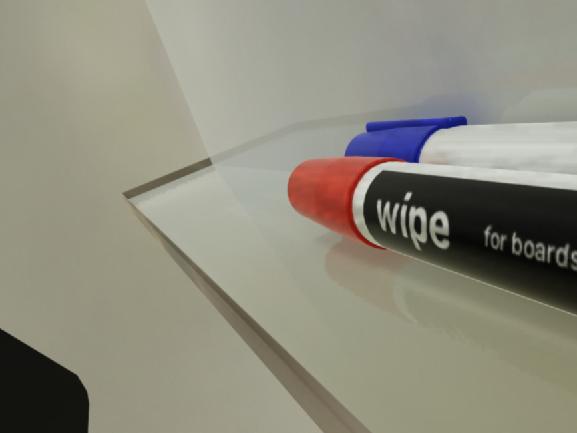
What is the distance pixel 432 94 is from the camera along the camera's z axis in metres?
0.16

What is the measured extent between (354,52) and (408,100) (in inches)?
1.10

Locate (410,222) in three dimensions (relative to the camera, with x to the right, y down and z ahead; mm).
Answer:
(18, 1, 105)

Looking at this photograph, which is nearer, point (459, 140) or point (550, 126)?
point (550, 126)

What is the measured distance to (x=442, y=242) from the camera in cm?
9.7

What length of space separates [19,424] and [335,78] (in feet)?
0.52

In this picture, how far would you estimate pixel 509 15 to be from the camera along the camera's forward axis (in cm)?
12.3

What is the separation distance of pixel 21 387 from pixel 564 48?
0.690ft

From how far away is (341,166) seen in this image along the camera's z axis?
0.455 feet

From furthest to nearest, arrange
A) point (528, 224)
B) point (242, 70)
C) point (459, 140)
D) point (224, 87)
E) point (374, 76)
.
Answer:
point (224, 87)
point (242, 70)
point (374, 76)
point (459, 140)
point (528, 224)

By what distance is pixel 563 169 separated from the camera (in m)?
0.10

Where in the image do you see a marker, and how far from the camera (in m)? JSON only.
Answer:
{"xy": [526, 235], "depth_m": 0.078}

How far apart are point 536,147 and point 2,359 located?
0.663ft

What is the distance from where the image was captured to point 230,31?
1.023ft

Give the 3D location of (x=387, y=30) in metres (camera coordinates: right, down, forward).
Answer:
(0.024, -0.044, 0.169)

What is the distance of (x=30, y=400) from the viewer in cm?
24.9

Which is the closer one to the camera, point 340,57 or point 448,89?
point 448,89

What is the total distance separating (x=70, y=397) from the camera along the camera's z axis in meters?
0.26
